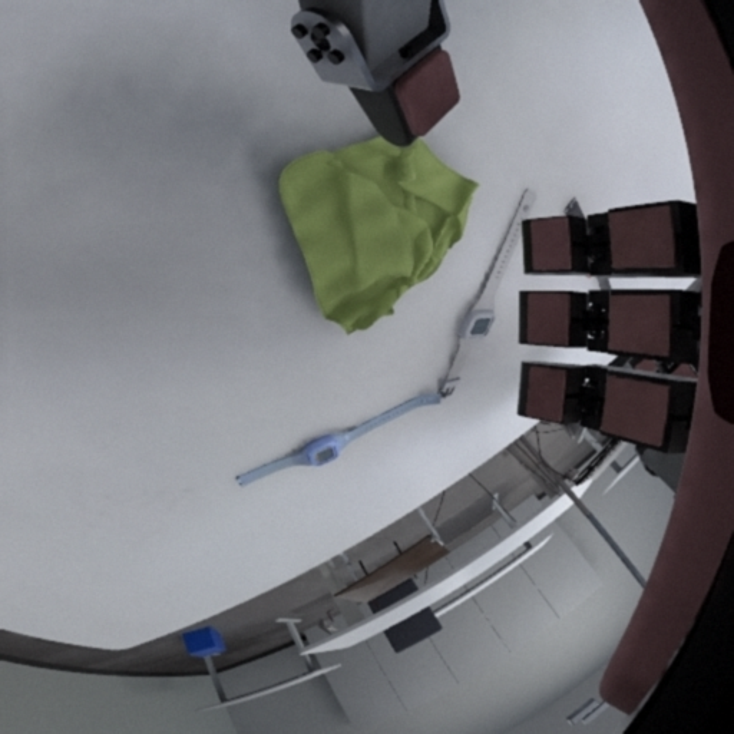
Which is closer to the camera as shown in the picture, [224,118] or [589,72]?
[224,118]

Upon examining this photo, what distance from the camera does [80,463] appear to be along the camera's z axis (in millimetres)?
233

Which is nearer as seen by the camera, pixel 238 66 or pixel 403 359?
pixel 238 66

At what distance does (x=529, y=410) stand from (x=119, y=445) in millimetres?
277

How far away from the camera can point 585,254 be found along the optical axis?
0.147 metres

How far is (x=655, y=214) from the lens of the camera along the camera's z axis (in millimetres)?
107

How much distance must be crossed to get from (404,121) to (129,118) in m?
0.136

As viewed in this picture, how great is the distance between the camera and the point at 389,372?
33.5 cm

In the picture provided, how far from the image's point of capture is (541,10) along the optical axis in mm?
161

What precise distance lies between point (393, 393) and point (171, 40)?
323 millimetres

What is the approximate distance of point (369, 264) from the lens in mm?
217

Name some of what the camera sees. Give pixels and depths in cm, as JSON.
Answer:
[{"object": "green cloth", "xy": [402, 218], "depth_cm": 21.5}, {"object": "white watch", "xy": [470, 324], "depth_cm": 32.7}, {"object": "blue watch", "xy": [324, 445], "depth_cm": 34.0}]

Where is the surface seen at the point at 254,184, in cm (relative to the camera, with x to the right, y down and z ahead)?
(-6.0, -9.7, 18.1)

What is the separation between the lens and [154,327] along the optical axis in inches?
8.03

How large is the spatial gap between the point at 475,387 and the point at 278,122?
0.349 m

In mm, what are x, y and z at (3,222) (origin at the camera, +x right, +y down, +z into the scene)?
(-183, -72, 119)

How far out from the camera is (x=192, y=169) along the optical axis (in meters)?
0.160

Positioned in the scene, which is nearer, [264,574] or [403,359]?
[403,359]
